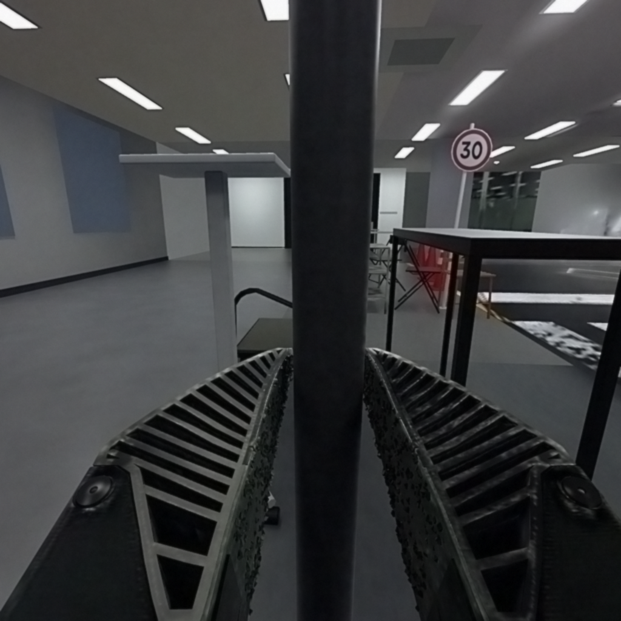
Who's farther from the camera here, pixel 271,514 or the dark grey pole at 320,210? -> pixel 271,514
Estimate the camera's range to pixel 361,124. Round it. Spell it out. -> seven centimetres
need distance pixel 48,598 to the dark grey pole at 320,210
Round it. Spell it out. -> seven centimetres
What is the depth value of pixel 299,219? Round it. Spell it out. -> seven centimetres
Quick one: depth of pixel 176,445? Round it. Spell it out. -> six centimetres
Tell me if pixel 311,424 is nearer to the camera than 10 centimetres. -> yes
